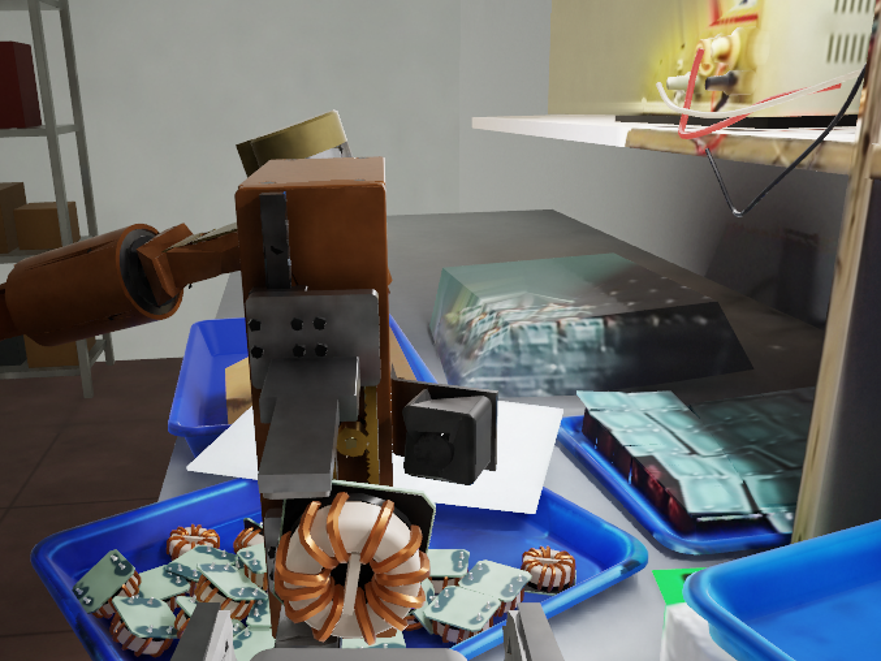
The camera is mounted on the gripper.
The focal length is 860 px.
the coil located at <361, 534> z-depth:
7 inches
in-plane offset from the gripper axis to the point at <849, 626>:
right by 9 inches / down by 6 inches
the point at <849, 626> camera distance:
16 inches
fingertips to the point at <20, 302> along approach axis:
15 inches
